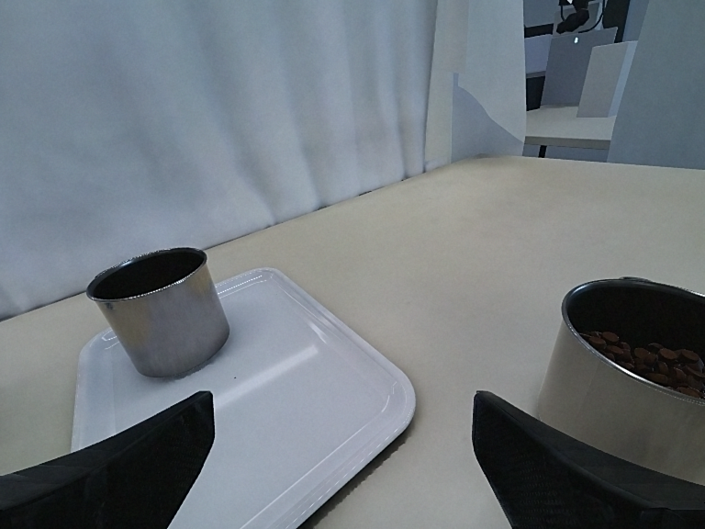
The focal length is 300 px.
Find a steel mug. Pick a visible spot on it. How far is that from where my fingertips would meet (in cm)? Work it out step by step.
Where the fingertips would meet: pixel (344, 413), depth ~ 11.7 cm
Steel mug: pixel (176, 294), depth ~ 21.8 cm
Forward = object depth - fingertip depth = 21.8 - 11.7 = 10.1 cm
Right of the fingertips ~ -12.4 cm
Down from the fingertips ~ -3.6 cm
Distance = sqrt(forward**2 + right**2 + down**2) = sqrt(10.1**2 + (-12.4)**2 + (-3.6)**2) = 16.4 cm
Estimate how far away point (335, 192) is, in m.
0.589
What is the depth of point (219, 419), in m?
0.206
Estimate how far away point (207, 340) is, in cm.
24.7
